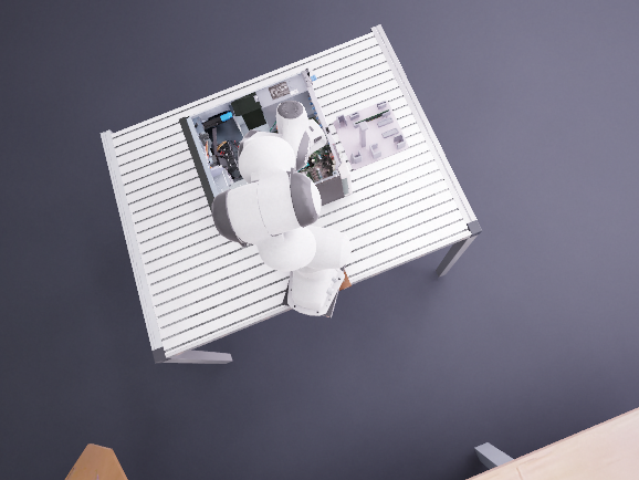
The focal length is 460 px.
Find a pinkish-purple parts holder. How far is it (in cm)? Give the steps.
Location: (358, 138)
Opposite edges: (342, 145), (397, 121)
Size in pixels = sqrt((397 - 342)^2 + (145 - 121)^2) = 60 px
True size ≈ 22.1 cm
Distance = focal length * true size / size in pixels = 460 * 22.1 / 60 = 169.4 cm
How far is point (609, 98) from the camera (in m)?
2.521
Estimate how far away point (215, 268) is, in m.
1.631
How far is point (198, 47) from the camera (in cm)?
275.1
